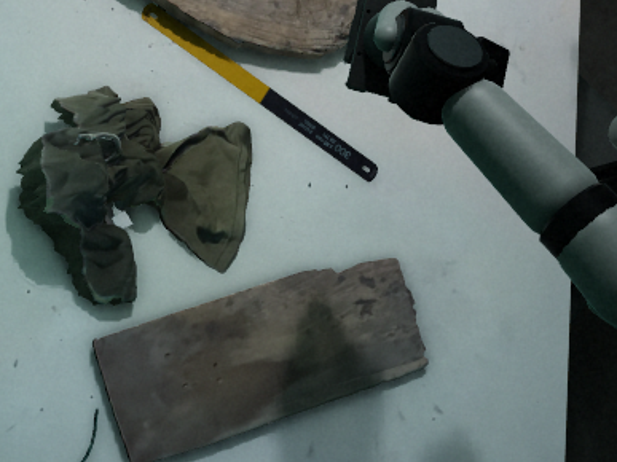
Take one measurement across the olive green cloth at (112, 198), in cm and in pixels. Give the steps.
True size ≈ 26.9 cm
Endpoints: (16, 173), (245, 234)
Size in pixels = √((245 − 16)² + (234 − 173)²) = 237 px
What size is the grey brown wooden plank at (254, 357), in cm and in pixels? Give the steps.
True size ≈ 36.3 cm
Endpoints: (110, 405), (412, 306)
Size in pixels = √((412 − 110)² + (405 − 306)²) = 318 px
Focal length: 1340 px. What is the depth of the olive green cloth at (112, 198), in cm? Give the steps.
Depth = focal length × true size / size in pixels = 1340 × 26.9 / 237 = 152.1 cm
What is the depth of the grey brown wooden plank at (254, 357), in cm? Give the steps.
Depth = focal length × true size / size in pixels = 1340 × 36.3 / 318 = 153.0 cm
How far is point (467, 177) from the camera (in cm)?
156.0
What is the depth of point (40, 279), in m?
1.479
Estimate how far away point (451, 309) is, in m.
1.541
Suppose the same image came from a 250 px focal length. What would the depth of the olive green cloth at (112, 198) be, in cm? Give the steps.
Depth = focal length × true size / size in pixels = 250 × 26.9 / 237 = 28.4 cm
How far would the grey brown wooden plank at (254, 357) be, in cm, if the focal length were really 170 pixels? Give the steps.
Depth = focal length × true size / size in pixels = 170 × 36.3 / 318 = 19.4 cm
